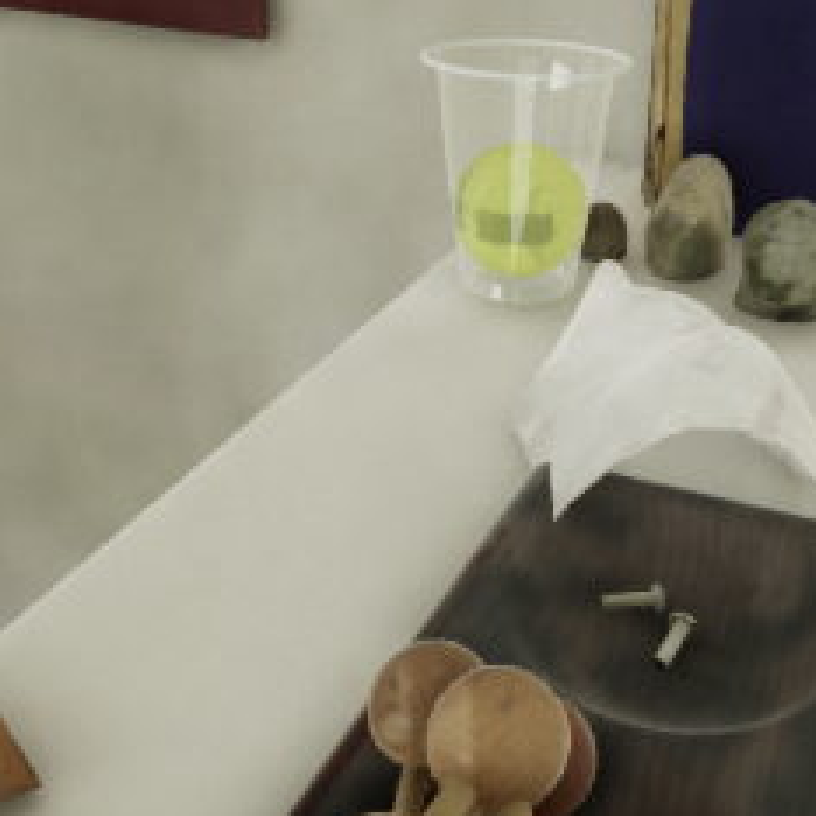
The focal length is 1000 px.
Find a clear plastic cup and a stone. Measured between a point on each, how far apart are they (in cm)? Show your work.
Clear plastic cup: pixel (506, 155), depth ~ 43.6 cm
Stone: pixel (793, 250), depth ~ 44.6 cm
Difference across the image ~ 13.4 cm
Depth difference = 44.6 - 43.6 = 1.0 cm
Total distance = sqrt(difference across the image**2 + depth difference**2) = sqrt(13.4**2 + 1.0**2) = 13.4 cm
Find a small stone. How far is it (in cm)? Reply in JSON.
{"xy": [702, 218], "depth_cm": 50.1}
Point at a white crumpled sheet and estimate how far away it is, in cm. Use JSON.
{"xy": [653, 386], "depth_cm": 29.2}
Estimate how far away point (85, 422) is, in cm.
97.1
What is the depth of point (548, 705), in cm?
16.5
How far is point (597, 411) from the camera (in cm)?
30.6
